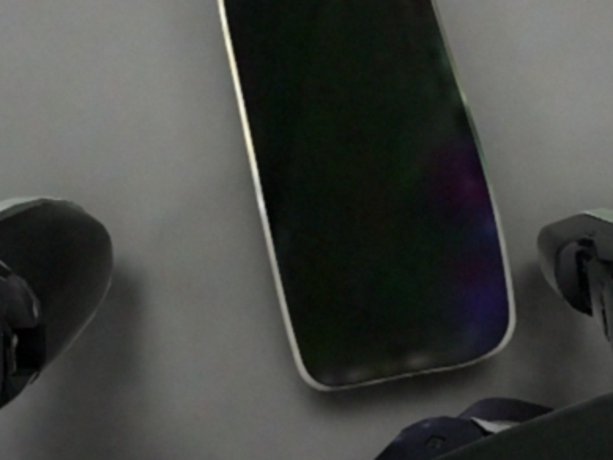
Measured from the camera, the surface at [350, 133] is 12 centimeters away.
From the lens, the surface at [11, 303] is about 9 centimeters away.
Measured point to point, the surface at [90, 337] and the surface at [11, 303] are 6 centimeters apart.
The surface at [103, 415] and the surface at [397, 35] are 12 centimeters apart.
